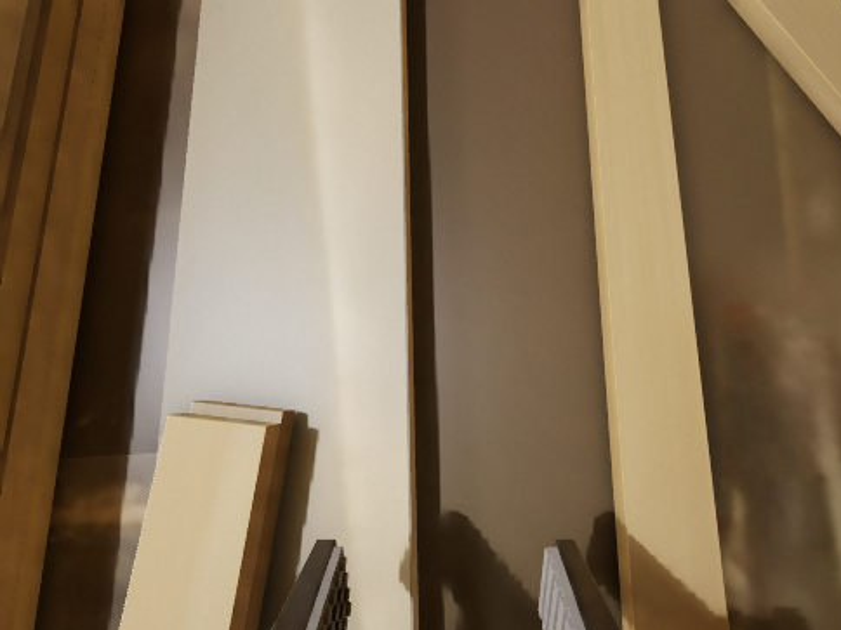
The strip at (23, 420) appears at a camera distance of 13.9 cm.
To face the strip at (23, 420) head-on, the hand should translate 16.2 cm left and 1.4 cm up.
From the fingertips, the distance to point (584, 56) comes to 22.4 cm.
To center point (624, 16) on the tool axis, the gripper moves 8.5 cm right and 17.9 cm up.
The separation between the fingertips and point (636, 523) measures 8.1 cm.
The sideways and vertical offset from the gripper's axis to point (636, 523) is 7.1 cm right and 1.9 cm down.
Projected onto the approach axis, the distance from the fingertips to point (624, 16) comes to 13.7 cm.
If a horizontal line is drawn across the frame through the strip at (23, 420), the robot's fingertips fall below it.
